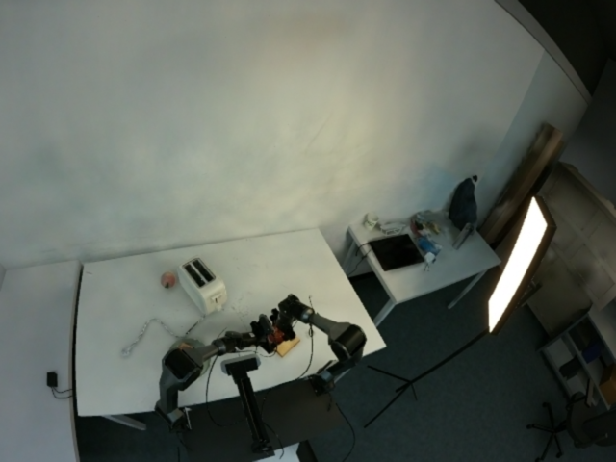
Would the surface at [263, 162] be more than 3 m from the camera in this shot? Answer in JSON. -> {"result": false}
How much extra distance from the camera does the rucksack at [464, 212] have compared with the surface at [290, 374]? I need it in m. Round it. Answer in JSON. -> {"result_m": 0.9}
Need depth of the blue packet at [423, 245] from the camera. I need it in m. Round it. Answer in JSON. -> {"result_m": 1.7}
Give me the range from the camera to the white toaster at [195, 273]. I need it in m. Round it. Answer in JSON. -> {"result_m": 1.1}
The surface at [411, 93] to the surface at [387, 215], how far? I need it in m. Round it. Answer in JSON. -> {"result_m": 0.9}
